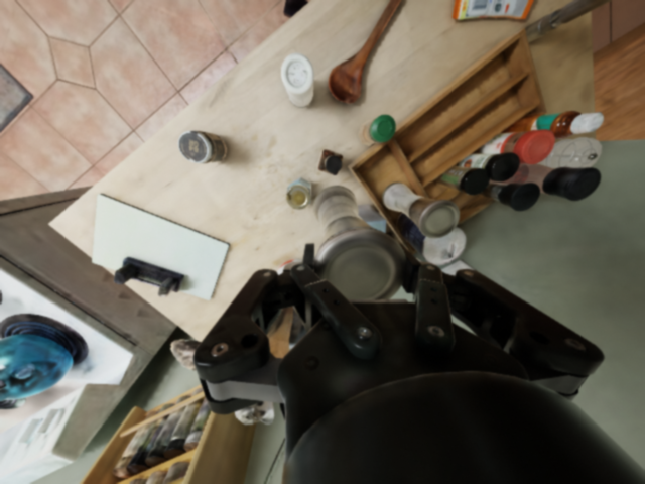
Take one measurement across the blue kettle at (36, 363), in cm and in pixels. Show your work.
Actual size ≈ 16.1 cm
Opposite edges: (36, 336), (36, 394)
Size in the image = 394 - 336 = 58 px
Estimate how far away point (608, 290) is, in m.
0.263
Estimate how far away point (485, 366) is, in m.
0.068
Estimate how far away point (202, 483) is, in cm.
27.1
